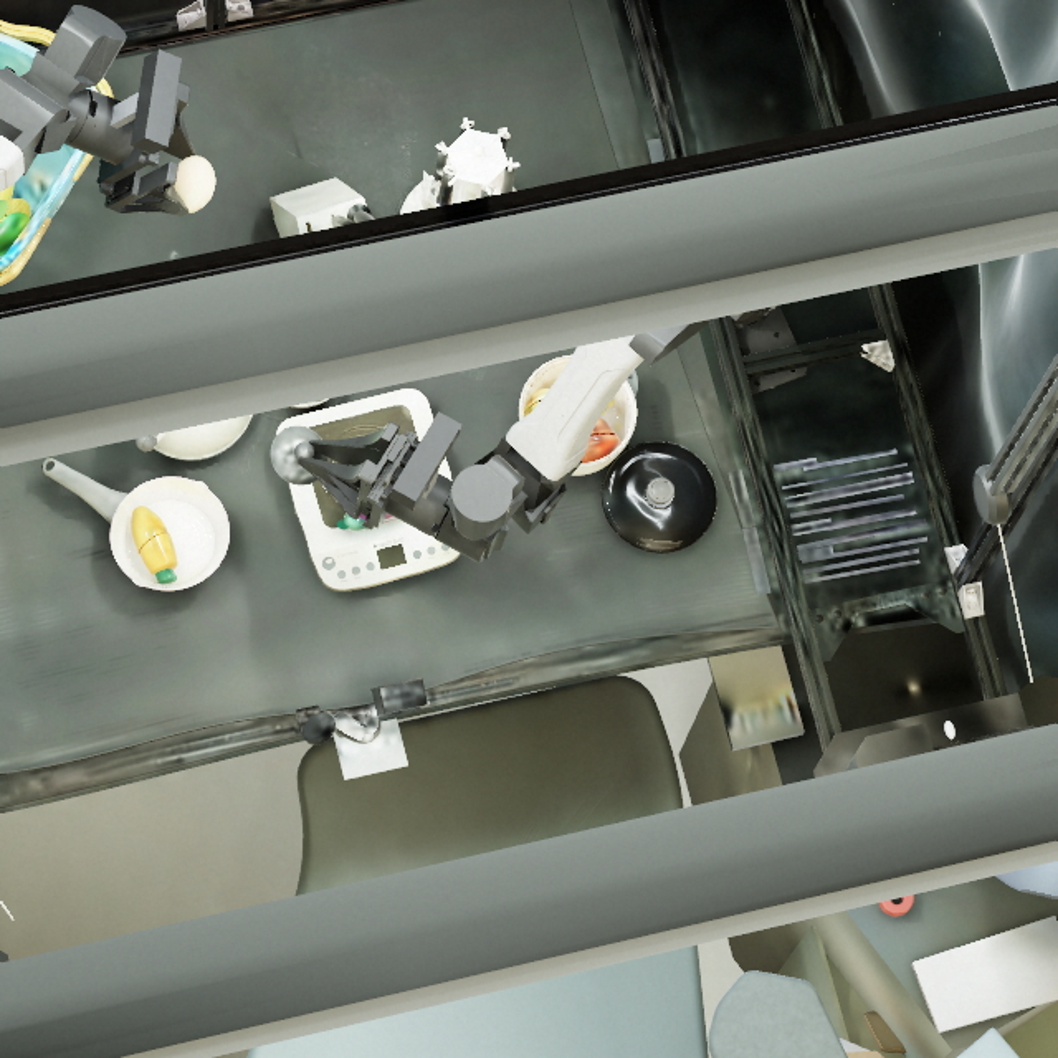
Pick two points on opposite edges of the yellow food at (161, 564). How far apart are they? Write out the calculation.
Physical size ≈ 4.9 cm
Edges: (152, 537), (168, 584)
Size in pixels = √((168 − 152)² + (584 − 537)²) = 50 px
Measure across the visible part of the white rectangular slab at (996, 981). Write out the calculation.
Physical size ≈ 7.9 cm
Edges: (983, 939), (1007, 1013)
Size in pixels = √((1007 − 983)² + (1013 − 939)²) = 78 px
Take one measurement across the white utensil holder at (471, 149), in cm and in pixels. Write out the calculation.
Physical size ≈ 5.4 cm
Edges: (451, 165), (505, 156)
Size in pixels = √((505 − 451)² + (165 − 156)²) = 55 px
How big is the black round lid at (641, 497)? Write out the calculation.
Physical size ≈ 11.6 cm
Edges: (601, 497), (717, 497)
Size in pixels = 717 − 601 = 116 px
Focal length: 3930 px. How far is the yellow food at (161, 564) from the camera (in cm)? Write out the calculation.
Depth = focal length × physical size ÷ size in pixels = 3930 × 4.9 ÷ 50 = 385.1 cm
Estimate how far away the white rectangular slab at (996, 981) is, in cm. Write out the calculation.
Depth = focal length × physical size ÷ size in pixels = 3930 × 7.9 ÷ 78 = 398.0 cm
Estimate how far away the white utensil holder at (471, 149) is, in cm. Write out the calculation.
Depth = focal length × physical size ÷ size in pixels = 3930 × 5.4 ÷ 55 = 385.9 cm
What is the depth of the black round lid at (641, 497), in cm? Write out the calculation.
Depth = focal length × physical size ÷ size in pixels = 3930 × 11.6 ÷ 116 = 393.0 cm
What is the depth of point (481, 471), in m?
3.657
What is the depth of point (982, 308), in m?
3.815
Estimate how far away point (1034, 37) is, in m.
3.433
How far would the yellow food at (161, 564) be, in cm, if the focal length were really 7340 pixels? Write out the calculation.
Depth = focal length × physical size ÷ size in pixels = 7340 × 4.9 ÷ 50 = 719.3 cm
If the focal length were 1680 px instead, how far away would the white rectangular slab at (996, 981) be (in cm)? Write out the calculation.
Depth = focal length × physical size ÷ size in pixels = 1680 × 7.9 ÷ 78 = 170.2 cm
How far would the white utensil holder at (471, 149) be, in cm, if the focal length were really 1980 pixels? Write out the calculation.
Depth = focal length × physical size ÷ size in pixels = 1980 × 5.4 ÷ 55 = 194.4 cm
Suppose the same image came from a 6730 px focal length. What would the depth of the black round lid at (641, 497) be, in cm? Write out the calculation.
Depth = focal length × physical size ÷ size in pixels = 6730 × 11.6 ÷ 116 = 673.0 cm
